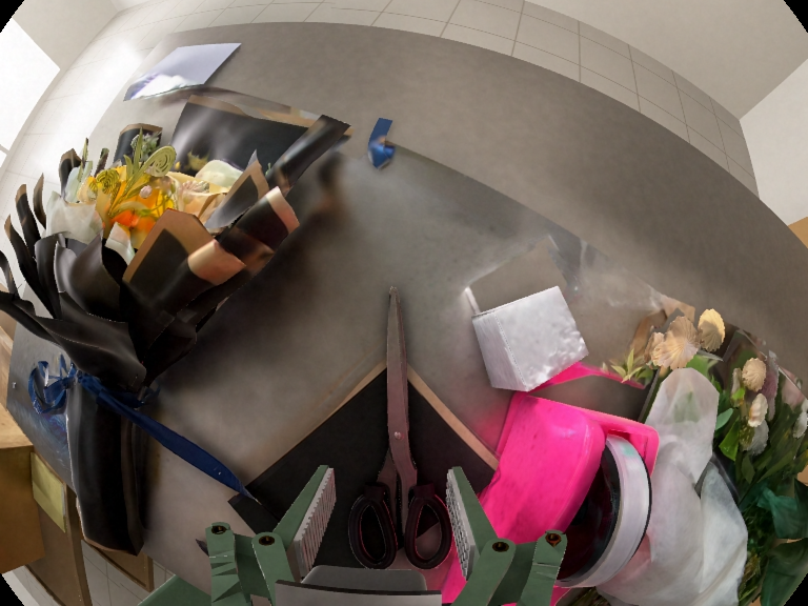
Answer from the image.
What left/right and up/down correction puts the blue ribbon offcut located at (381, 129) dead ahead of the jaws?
left: 1 cm; up: 25 cm
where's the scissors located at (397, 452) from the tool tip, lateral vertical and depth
right: 0 cm; up: 0 cm; forward: 4 cm
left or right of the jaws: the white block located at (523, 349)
right
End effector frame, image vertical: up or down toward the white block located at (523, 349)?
up
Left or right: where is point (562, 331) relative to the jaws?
right
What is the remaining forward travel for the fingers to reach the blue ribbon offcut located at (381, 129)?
about 9 cm
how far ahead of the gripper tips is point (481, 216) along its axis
about 7 cm
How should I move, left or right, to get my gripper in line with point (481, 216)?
right
